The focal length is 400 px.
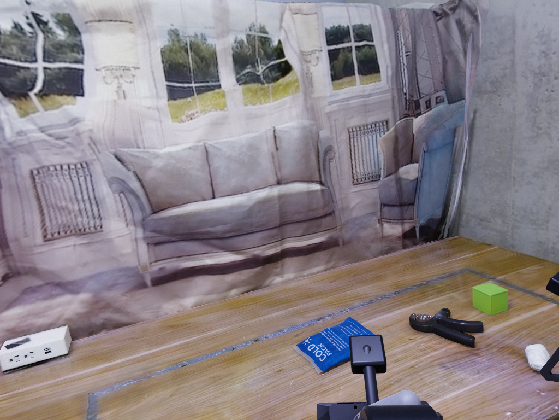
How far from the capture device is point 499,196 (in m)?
1.32

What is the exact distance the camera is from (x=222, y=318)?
1.06 meters

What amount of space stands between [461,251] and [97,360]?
3.717ft

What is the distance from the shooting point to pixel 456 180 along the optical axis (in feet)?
4.85

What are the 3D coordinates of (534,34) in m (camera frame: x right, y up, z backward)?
(0.719, 0.494, -1.115)

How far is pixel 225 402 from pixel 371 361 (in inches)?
15.22

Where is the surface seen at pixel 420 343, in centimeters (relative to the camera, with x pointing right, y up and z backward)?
(30.2, -28.6, -84.7)

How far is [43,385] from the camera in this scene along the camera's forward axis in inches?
33.73

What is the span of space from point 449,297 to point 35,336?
104.9 cm

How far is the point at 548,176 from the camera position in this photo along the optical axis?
3.769ft

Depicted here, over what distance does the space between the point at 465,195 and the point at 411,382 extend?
919mm

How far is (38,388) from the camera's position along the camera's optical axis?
847 mm

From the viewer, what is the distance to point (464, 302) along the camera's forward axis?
0.99 m

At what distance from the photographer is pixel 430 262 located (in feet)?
4.16

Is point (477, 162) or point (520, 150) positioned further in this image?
point (477, 162)

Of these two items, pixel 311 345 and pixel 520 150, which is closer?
pixel 311 345

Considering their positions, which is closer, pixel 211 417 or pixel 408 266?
pixel 211 417
